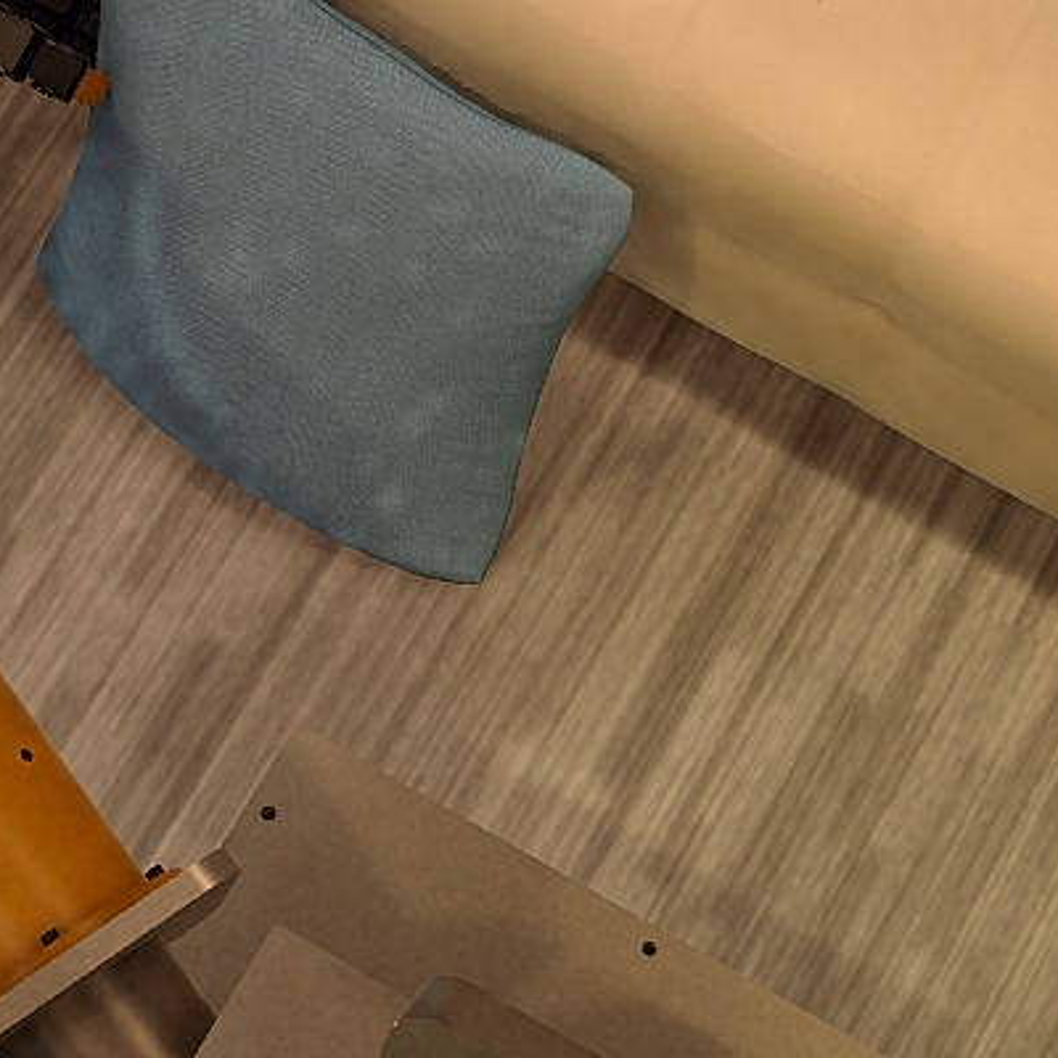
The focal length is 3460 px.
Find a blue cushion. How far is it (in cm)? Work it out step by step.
Pixel: (382, 361)
Endpoints: (77, 167), (552, 364)
Span in the image = √((552 - 77)² + (364 - 167)²) = 514 px
True span ≈ 37.7 cm
Depth = focal length · true span / span in the image = 3460 · 37.7 / 514 = 253.8 cm
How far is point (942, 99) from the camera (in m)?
2.382
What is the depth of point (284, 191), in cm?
244.3
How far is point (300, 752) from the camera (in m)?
2.205
